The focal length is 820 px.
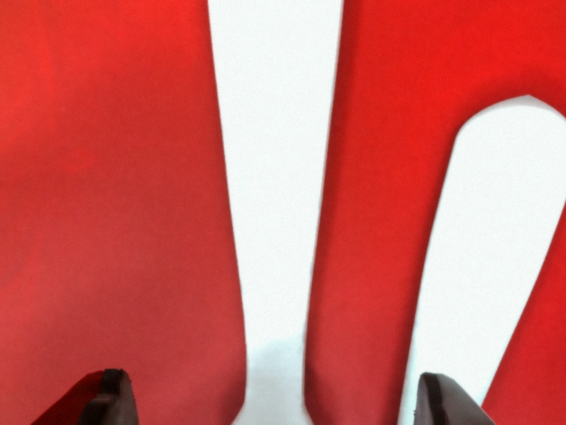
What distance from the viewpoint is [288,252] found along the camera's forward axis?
0.15 meters

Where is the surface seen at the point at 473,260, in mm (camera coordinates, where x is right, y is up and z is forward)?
(34, -9, 146)

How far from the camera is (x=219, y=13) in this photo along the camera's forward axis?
0.420 ft

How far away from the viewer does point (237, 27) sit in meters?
0.13

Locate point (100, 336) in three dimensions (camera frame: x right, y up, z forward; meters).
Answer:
(-0.037, -0.026, 0.168)

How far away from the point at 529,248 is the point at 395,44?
44 millimetres

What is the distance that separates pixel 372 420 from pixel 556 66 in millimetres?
85

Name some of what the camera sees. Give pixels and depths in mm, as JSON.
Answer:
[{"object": "white utensil", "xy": [264, 102], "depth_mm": 136}, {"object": "white spoon", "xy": [475, 240], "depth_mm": 145}]

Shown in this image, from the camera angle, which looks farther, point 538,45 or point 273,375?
point 273,375

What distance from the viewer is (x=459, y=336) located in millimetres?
153

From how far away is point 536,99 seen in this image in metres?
0.14

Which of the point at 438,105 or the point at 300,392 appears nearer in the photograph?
the point at 438,105

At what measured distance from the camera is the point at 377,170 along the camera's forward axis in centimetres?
14.7

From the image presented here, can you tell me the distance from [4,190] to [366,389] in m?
0.08

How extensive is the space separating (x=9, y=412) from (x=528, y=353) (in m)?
0.11

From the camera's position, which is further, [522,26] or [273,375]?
[273,375]

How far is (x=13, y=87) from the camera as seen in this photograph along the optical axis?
14.0 centimetres

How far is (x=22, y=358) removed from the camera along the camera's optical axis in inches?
6.75
